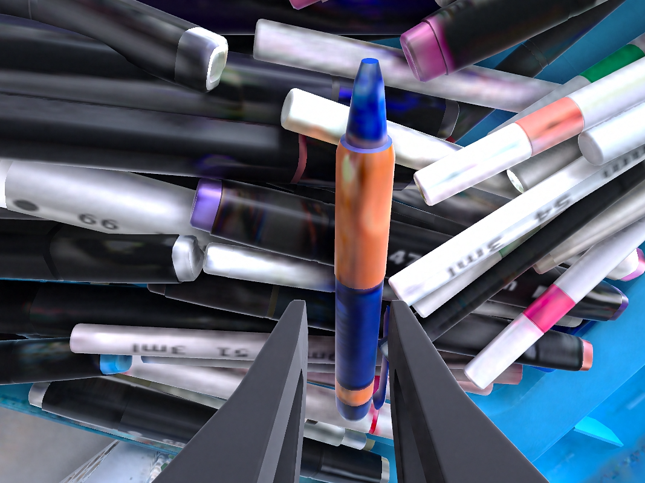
Looking through the camera, the point at (138, 448) is about 21.3 centimetres away.
In this photo, of the point at (332, 46) and the point at (113, 463), the more distant one is the point at (113, 463).
Seen from the camera, the white marker at (578, 177) lies at a depth of 11.2 centimetres.
From where the picture was taken, the point at (583, 271) is about 13.7 centimetres away.
